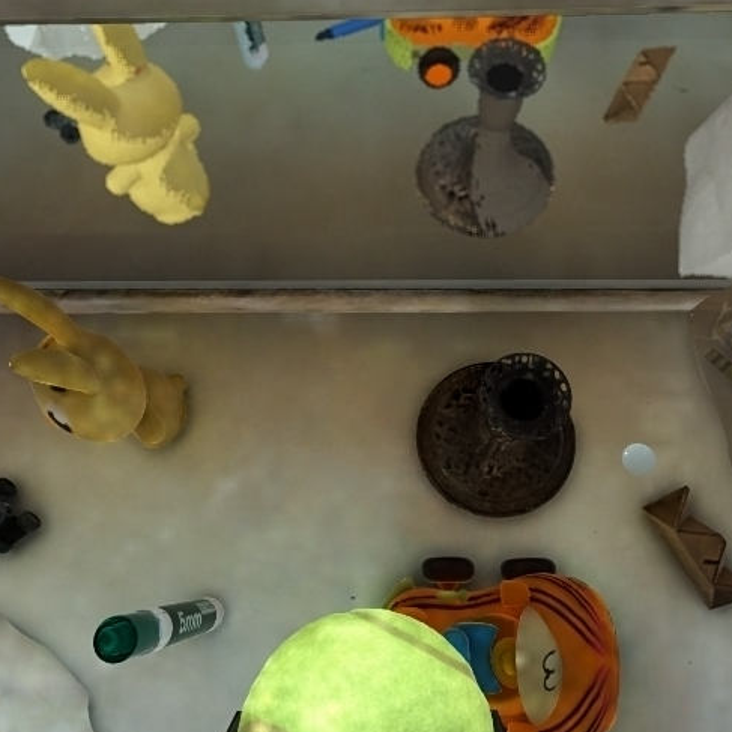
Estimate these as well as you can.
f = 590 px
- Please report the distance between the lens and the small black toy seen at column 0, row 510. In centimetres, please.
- About 33.4 cm from the camera.
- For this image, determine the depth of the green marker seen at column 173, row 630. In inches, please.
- I'd say 9.7 in.
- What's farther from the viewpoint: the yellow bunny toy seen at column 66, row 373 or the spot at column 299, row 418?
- the spot at column 299, row 418
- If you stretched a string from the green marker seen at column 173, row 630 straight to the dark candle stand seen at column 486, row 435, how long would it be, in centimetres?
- Roughly 17.9 cm.
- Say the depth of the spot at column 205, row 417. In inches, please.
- Looks like 14.3 in.
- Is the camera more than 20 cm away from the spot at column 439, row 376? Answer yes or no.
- yes
